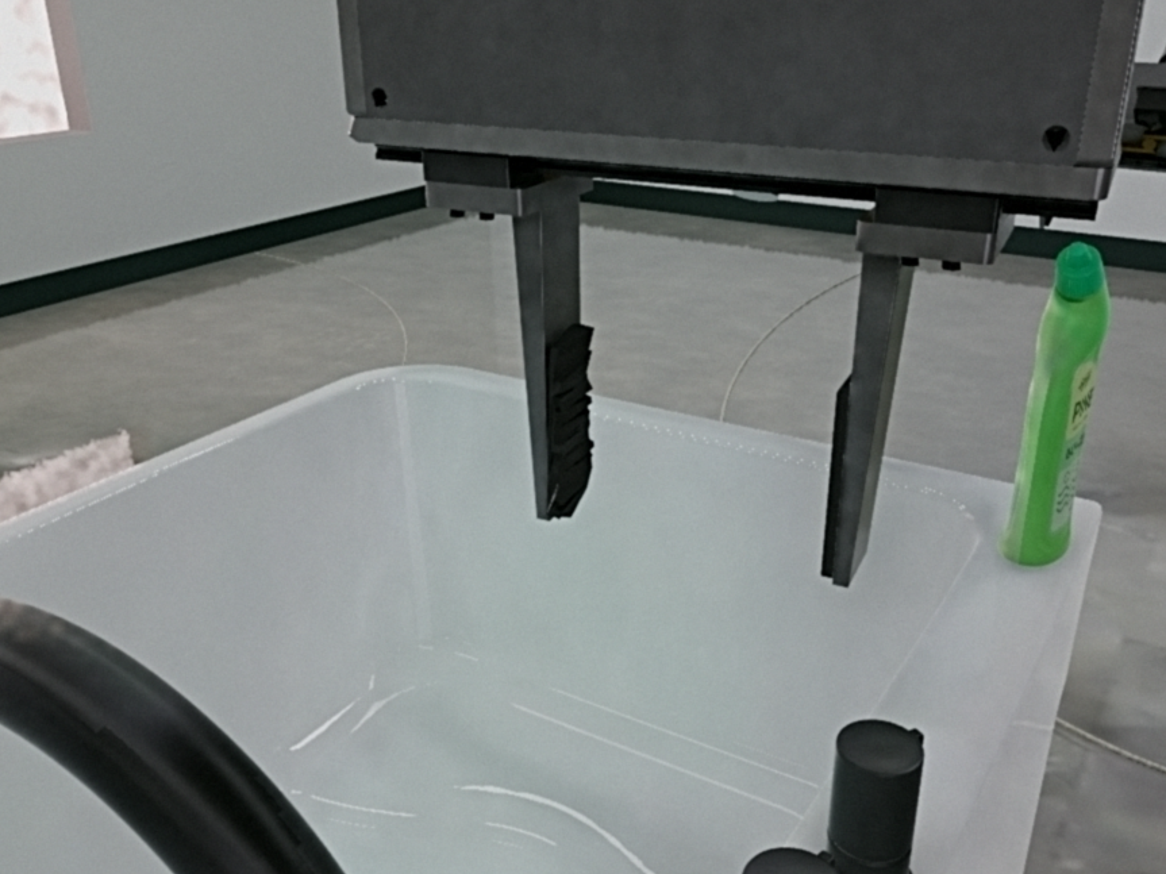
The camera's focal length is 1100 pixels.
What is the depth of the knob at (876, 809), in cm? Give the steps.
True size ≈ 3.9 cm
Edges: (829, 805), (917, 814)
Size in pixels = sqrt((917 - 829)^2 + (814 - 805)^2) = 88 px
Depth = focal length * true size / size in pixels = 1100 * 3.9 / 88 = 48.8 cm
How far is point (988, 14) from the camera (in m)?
0.191
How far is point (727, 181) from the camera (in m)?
0.230
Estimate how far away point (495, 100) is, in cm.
23.6
